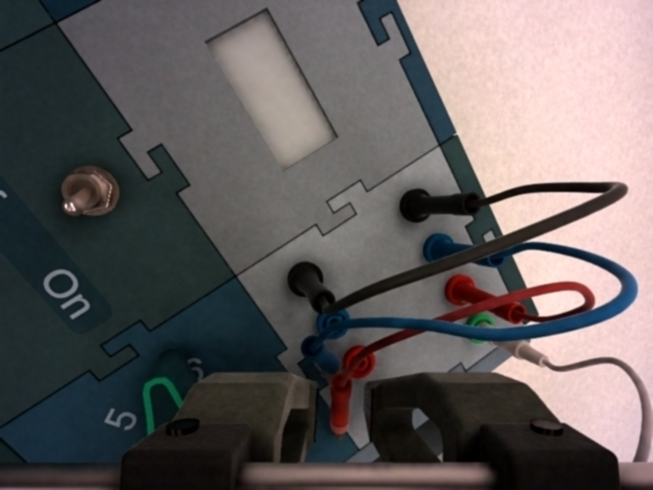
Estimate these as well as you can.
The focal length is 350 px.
- depth reading for the black plug seen at <309, 282> (metres): 0.12
- farther of the black wire seen at <560, 219> and the red wire seen at <585, 291>: red wire
- the red plug seen at <342, 397> distance from viewpoint (metres): 0.12
- real distance the black plug seen at <309, 282> to the red plug seen at <342, 397> (metres): 0.04
- the point at <631, 383> observed depth (metres): 0.31
- 3D dist the blue wire seen at <522, 333> to the black wire seen at <560, 219> (metres): 0.02
- sensor-to-point at <462, 420> distance (metres): 0.06
